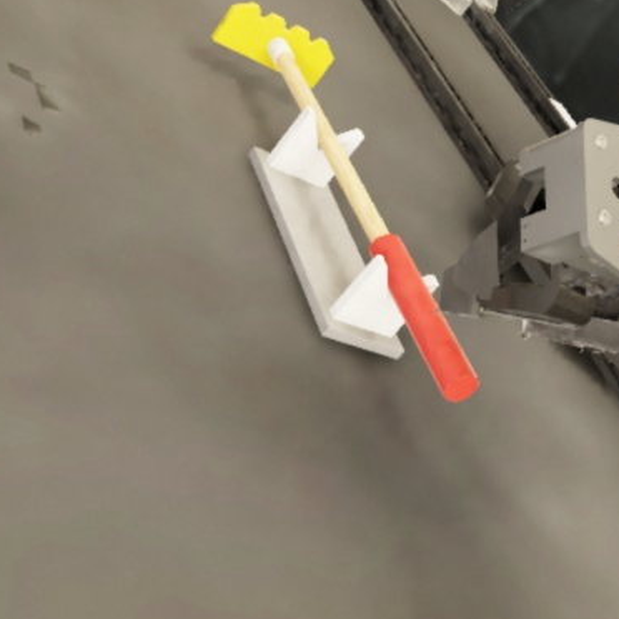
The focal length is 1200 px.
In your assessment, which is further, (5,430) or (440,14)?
(440,14)

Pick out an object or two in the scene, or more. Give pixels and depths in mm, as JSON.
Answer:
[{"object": "holder", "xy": [295, 200], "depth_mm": 567}]

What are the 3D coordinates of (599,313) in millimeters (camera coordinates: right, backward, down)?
(113, -461, 2)

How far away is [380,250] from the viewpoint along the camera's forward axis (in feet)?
1.68

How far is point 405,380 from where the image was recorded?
20.57 inches

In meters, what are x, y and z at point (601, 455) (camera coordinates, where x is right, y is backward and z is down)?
(0.146, -0.591, 0.073)

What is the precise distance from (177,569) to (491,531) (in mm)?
166

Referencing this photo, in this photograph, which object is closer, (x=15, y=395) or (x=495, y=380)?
(x=15, y=395)

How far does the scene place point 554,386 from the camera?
2.018ft

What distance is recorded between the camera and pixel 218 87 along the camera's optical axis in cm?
62.3

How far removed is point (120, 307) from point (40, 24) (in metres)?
0.18

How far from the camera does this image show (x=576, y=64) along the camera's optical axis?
0.99 metres

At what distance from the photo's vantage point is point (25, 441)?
356mm

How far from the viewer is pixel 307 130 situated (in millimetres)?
568

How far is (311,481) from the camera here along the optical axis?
42.7cm

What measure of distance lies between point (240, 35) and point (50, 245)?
0.23 m

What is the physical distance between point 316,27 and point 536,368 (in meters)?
0.29

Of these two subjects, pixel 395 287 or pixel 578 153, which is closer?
pixel 578 153
